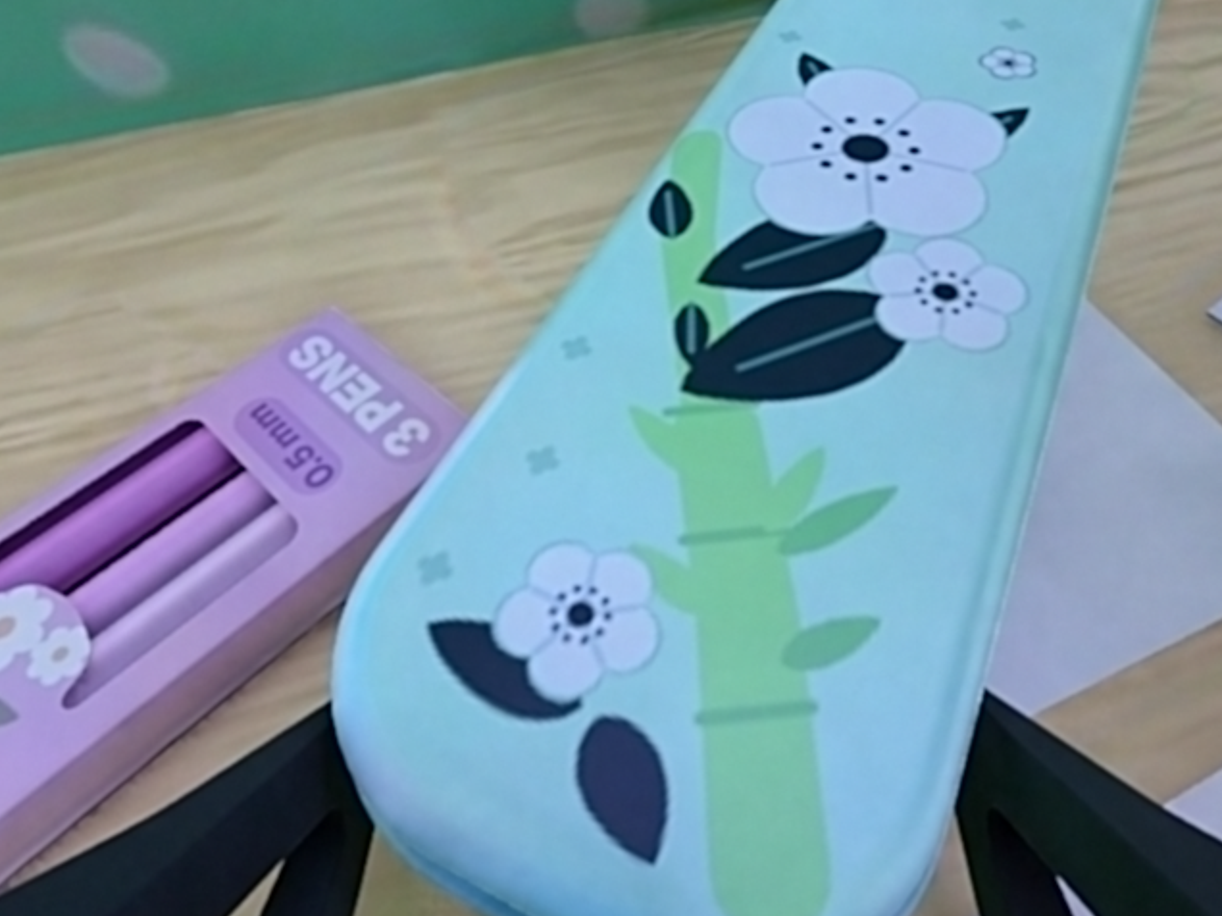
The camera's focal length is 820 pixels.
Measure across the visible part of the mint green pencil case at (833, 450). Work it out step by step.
Real span ~ 6.8 cm
Edges: (510, 367), (1031, 502)
Span in pixels = sqrt((1031 - 510)**2 + (502 - 367)**2) = 538 px
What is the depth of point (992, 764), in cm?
9.2
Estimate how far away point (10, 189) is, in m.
0.25
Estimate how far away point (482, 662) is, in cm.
8.7
